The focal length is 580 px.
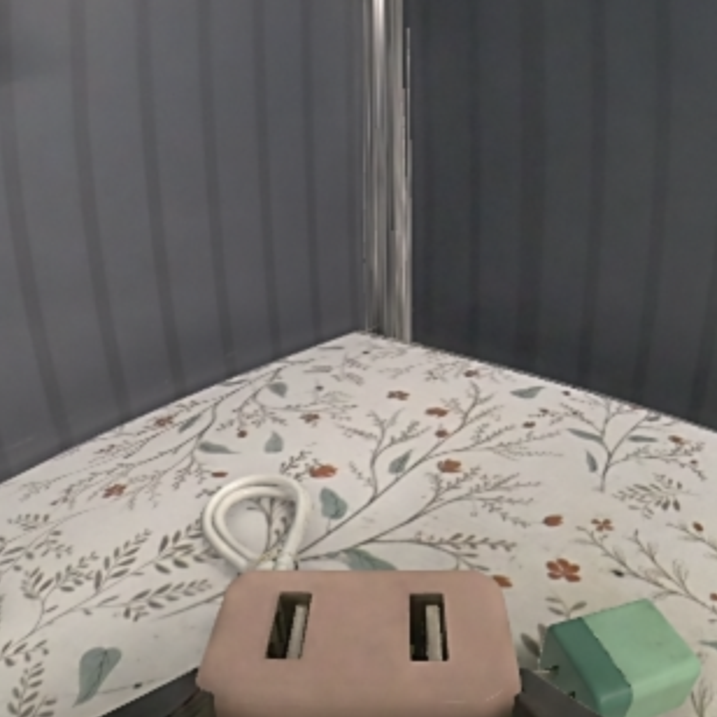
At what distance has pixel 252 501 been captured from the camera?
30.6 centimetres

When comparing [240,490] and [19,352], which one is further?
[19,352]

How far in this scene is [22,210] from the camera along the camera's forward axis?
364mm

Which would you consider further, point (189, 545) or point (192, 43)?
point (192, 43)

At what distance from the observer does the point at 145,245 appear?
448 mm

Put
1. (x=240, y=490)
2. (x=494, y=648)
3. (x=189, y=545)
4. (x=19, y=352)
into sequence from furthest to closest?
(x=19, y=352) → (x=240, y=490) → (x=189, y=545) → (x=494, y=648)

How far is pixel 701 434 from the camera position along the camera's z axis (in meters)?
0.361

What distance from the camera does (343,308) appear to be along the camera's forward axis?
2.080 ft

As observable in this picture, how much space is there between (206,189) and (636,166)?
359 mm

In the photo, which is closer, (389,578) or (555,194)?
(389,578)

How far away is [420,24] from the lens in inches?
21.13

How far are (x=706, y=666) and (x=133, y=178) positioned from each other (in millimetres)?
481

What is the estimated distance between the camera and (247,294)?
537 mm

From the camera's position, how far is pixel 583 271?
0.498 m

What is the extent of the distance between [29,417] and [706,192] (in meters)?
0.553

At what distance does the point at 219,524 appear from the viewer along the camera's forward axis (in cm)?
27.5

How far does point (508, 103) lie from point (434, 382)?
278 millimetres

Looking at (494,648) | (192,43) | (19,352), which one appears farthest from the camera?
(192,43)

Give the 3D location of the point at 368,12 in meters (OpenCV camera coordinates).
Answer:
(0.006, -0.367, 0.540)

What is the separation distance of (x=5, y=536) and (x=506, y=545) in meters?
0.279

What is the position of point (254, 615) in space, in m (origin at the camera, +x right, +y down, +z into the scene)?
(-0.014, 0.033, 0.070)

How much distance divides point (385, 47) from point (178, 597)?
1.760 ft

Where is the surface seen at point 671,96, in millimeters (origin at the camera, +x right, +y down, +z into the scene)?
(243, -227, 396)
